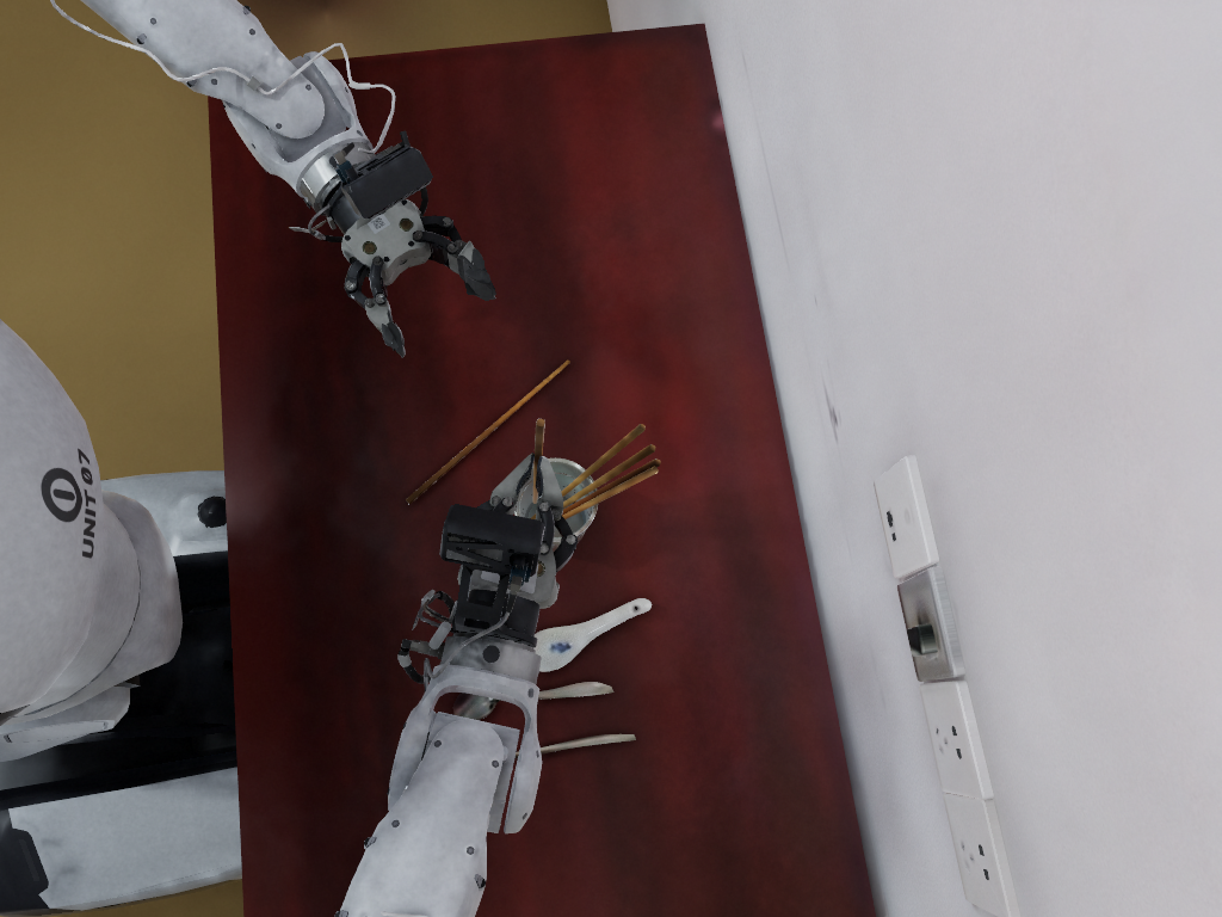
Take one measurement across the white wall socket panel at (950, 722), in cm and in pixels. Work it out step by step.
Physical size ≈ 8.4 cm
Opposite edges: (941, 681), (968, 796)
Apparent size = √((968 − 941)² + (796 − 681)²) = 118 px
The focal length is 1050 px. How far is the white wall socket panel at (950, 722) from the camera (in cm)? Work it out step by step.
Distance = focal length × physical size ÷ apparent size = 1050 × 8.4 ÷ 118 = 74.7 cm
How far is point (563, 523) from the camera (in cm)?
83.5
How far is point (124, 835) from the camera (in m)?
1.424
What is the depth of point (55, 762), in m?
1.577
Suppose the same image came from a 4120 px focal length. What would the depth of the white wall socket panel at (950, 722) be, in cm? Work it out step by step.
Distance = focal length × physical size ÷ apparent size = 4120 × 8.4 ÷ 118 = 293.3 cm
